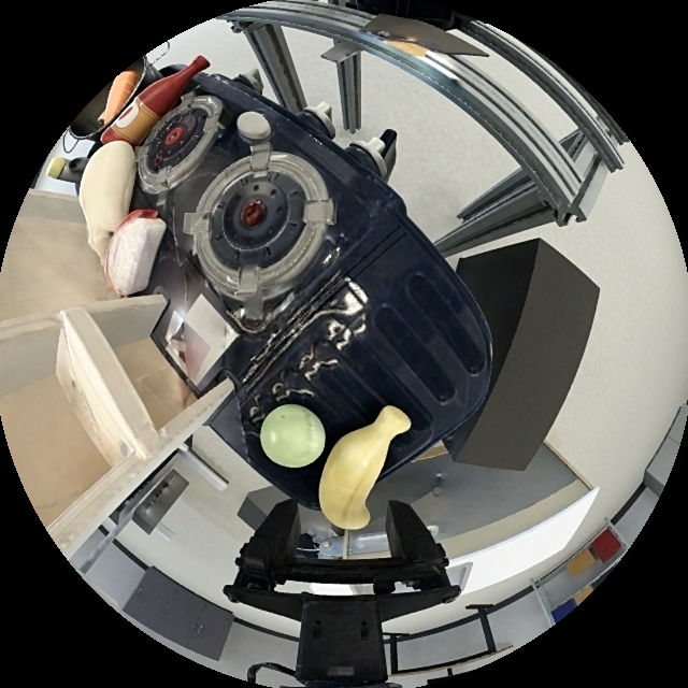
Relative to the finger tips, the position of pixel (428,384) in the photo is higher.
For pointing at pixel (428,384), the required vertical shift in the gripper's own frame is up.
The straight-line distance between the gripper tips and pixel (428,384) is 0.091m.
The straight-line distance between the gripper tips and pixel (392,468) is 0.044m.
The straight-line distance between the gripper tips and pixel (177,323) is 0.156m.
